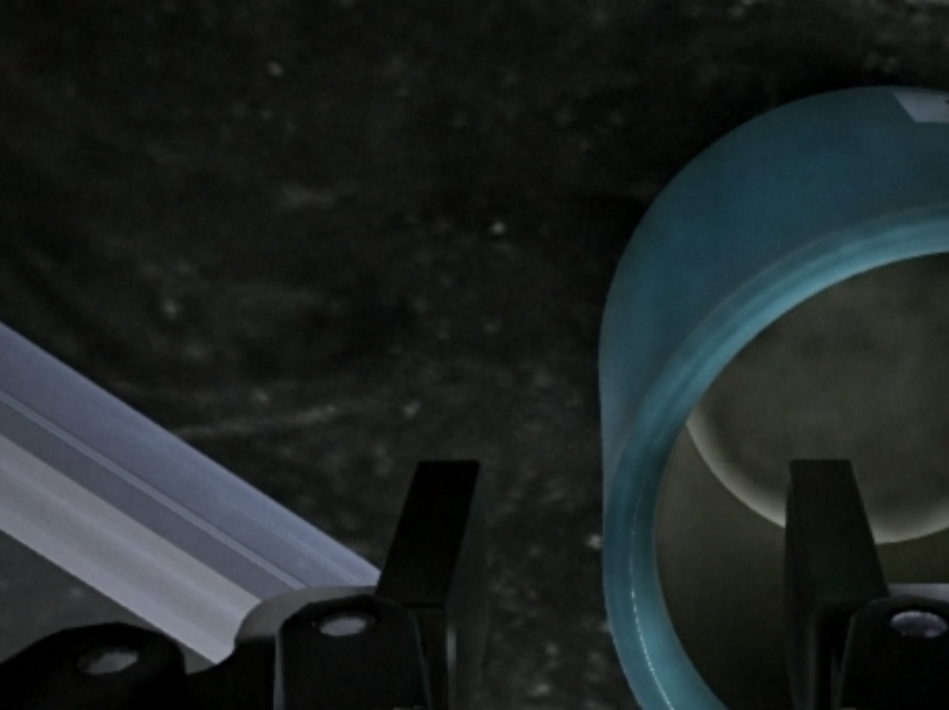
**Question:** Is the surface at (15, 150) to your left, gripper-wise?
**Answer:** Yes.

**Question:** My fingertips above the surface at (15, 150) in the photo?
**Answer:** No.

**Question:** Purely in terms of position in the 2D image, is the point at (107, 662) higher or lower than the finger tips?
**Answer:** Lower.

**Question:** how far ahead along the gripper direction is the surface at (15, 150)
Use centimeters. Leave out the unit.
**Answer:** 8.0

